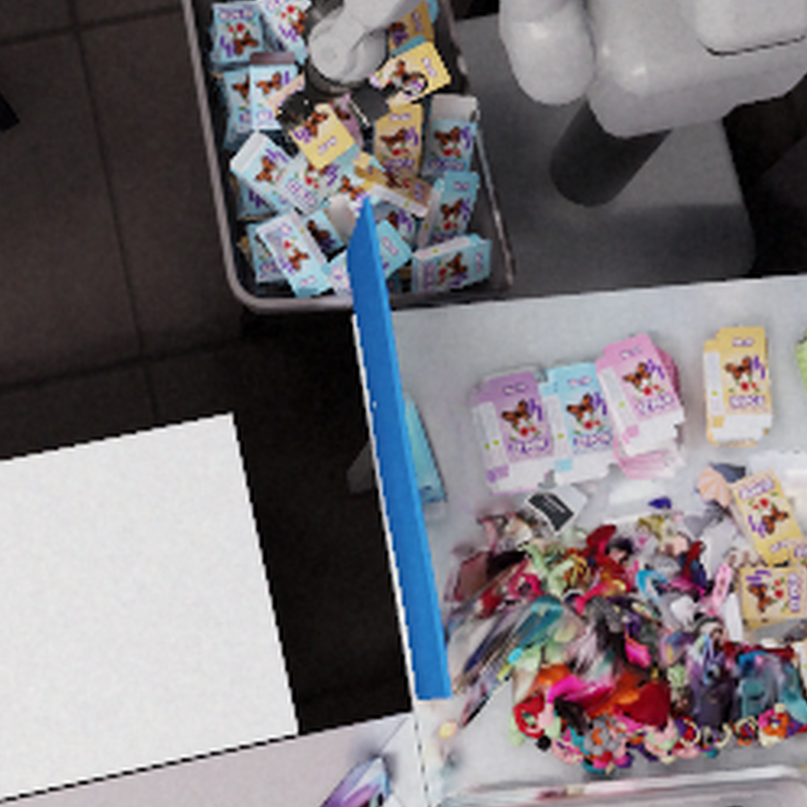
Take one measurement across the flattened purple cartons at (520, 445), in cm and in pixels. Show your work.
Real span: about 15.1 cm
Edge pixels: (504, 375), (530, 485)
Apparent span = sqrt((530 - 504)^2 + (485 - 375)^2) = 113 px
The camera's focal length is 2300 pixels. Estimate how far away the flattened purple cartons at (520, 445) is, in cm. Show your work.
Distance = focal length * real span / apparent span = 2300 * 15.1 / 113 = 307.3 cm
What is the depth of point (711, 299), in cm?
320.5
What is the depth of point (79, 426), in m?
3.874
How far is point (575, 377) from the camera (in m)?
3.128
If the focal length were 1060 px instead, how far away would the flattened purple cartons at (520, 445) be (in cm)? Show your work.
Distance = focal length * real span / apparent span = 1060 * 15.1 / 113 = 141.6 cm
